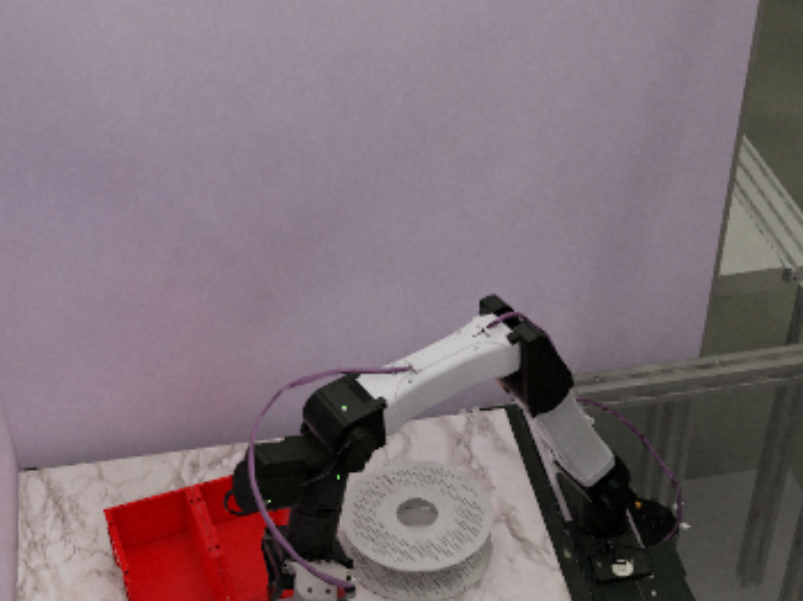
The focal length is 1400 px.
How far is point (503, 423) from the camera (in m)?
2.064
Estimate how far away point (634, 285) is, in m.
2.050
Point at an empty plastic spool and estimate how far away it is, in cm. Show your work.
Pixel: (411, 531)
Opposite edges: (344, 532), (490, 532)
Apparent size = 490 - 344 = 146 px
Physical size ≈ 19.0 cm
Depth = focal length * physical size / apparent size = 1400 * 19.0 / 146 = 182.2 cm
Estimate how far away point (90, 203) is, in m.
1.798
